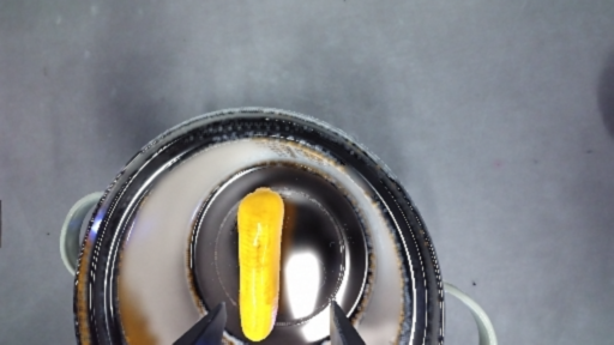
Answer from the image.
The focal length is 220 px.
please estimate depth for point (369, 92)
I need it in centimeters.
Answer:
27.3 cm
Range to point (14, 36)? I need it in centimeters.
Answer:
35.5 cm
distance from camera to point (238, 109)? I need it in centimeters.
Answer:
14.6 cm
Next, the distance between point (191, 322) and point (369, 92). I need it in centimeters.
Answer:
30.7 cm
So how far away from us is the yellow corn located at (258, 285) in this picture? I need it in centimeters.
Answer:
18.5 cm
